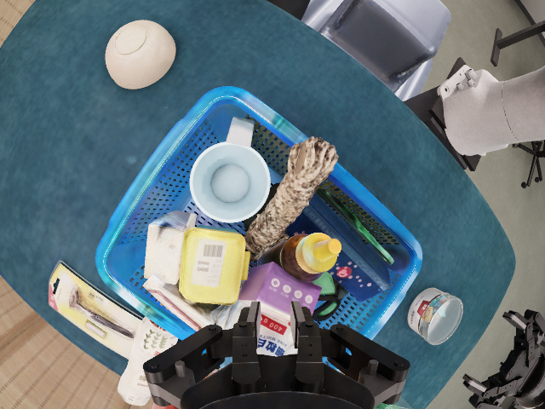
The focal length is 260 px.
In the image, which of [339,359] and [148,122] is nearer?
[339,359]

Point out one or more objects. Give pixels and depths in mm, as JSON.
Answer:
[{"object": "light blue cup", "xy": [230, 168], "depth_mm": 350}, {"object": "beige bowl", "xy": [128, 66], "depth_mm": 278}, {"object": "clear container", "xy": [422, 302], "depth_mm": 400}]

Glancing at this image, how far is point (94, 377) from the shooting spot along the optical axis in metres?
0.683

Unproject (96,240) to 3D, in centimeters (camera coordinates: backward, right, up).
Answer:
(-33.0, -27.0, -5.6)

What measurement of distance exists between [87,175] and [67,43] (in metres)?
0.257

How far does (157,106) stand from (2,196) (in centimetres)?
36.0

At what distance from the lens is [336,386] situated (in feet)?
0.297

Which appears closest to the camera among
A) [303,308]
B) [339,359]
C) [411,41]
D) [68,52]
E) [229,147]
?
[339,359]

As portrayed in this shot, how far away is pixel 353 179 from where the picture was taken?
277 mm

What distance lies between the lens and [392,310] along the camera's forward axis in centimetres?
29.9

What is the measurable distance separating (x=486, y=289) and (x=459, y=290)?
0.131 m

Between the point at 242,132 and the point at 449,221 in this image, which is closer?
the point at 242,132

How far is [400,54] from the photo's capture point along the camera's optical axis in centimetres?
44.7

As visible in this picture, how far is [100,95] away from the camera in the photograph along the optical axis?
12.38 inches

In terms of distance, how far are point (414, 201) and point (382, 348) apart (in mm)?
362

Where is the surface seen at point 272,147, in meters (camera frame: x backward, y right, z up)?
(-0.304, 0.001, 0.068)

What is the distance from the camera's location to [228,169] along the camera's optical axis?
0.350m

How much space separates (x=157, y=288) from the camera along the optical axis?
255 mm
